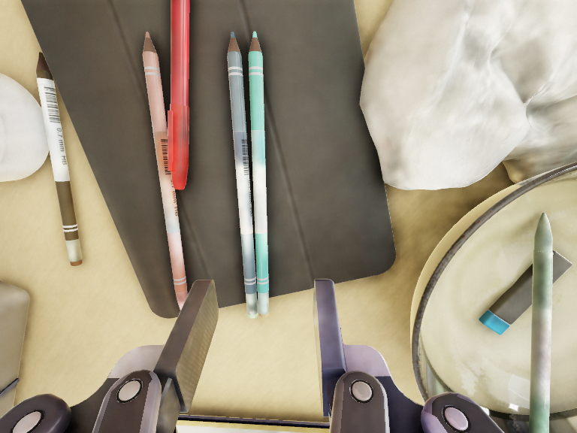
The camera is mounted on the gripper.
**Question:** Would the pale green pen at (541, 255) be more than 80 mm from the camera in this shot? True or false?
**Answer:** True

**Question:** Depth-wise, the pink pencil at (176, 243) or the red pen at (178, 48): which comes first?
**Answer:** red pen

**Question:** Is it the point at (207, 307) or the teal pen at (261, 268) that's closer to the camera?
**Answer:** point at (207, 307)

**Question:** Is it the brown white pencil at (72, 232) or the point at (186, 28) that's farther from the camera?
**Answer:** brown white pencil at (72, 232)

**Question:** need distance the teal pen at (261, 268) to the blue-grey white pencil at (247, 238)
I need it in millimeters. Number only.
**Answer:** 24

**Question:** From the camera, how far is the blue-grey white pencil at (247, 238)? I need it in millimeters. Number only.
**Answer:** 175

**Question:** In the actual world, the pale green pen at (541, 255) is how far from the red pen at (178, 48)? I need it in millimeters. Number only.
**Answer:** 259

